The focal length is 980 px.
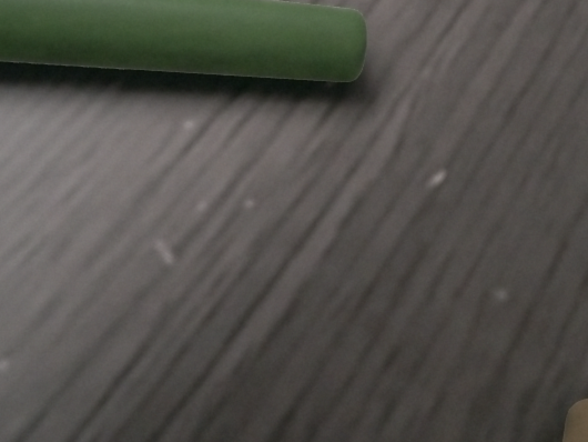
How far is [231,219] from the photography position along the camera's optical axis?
0.396 ft

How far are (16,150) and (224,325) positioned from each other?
3.4 cm

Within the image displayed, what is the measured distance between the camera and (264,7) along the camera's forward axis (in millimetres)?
124

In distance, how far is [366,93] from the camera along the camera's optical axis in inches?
5.24

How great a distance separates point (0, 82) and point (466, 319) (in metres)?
0.065

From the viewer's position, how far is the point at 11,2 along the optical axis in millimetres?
117

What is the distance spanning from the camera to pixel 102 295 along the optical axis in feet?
0.372

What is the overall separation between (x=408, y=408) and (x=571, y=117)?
0.165 feet

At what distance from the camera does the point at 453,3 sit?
0.143 m

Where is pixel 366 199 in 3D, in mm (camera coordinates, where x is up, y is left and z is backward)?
(3, -9, -125)

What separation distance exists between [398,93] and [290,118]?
1.6 cm

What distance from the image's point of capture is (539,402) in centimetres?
11.6

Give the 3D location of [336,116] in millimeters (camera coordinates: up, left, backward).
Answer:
(14, -6, -130)

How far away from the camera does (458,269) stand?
0.402ft

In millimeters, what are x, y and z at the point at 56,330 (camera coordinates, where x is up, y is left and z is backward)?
(-12, 26, -111)

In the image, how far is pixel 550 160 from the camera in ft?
0.435
